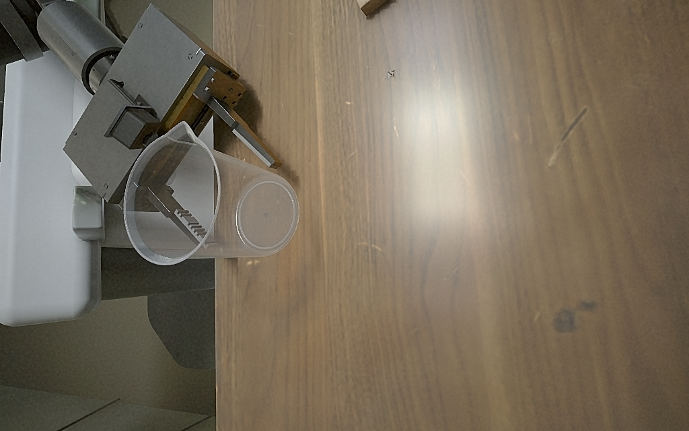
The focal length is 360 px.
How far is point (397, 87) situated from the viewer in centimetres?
26.3

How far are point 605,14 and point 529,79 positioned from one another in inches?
2.06

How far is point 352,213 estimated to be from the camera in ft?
0.878

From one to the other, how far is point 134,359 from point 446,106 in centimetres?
179.2

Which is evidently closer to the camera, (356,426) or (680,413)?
(680,413)

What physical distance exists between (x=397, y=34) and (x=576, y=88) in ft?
0.411

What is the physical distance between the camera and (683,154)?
0.629ft

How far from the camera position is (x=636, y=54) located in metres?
0.205

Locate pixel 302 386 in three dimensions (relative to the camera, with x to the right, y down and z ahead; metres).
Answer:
(-0.031, 0.127, 0.269)

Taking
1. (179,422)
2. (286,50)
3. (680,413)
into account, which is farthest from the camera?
(179,422)

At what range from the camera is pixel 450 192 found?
0.787ft

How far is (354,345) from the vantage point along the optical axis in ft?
0.839

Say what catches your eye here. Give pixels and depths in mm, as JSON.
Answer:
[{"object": "clear measuring cup", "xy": [227, 215], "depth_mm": 208}]

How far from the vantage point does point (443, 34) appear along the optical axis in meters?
0.253

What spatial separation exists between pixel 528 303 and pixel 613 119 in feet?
0.379

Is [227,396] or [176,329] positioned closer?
[227,396]

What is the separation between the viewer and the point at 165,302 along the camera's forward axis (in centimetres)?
102.1

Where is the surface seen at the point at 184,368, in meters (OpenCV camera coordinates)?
(-0.643, 0.613, 1.455)
